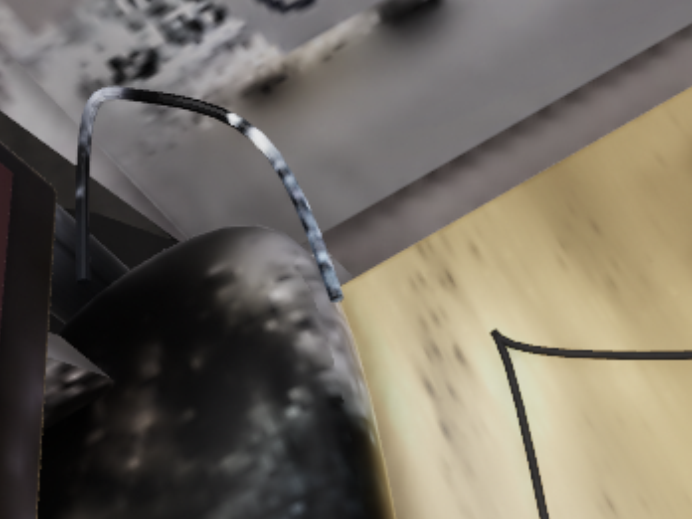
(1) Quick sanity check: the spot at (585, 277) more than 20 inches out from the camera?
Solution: no
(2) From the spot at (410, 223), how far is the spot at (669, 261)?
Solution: approximately 10.2 inches
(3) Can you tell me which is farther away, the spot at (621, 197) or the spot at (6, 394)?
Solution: the spot at (621, 197)
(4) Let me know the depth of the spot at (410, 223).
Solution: approximately 22.3 inches
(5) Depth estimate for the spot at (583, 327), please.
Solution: approximately 12.4 inches
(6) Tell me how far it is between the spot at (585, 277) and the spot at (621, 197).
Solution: approximately 1.1 inches
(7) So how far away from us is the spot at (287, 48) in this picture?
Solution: approximately 16.4 inches
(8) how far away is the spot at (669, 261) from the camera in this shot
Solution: approximately 12.4 inches
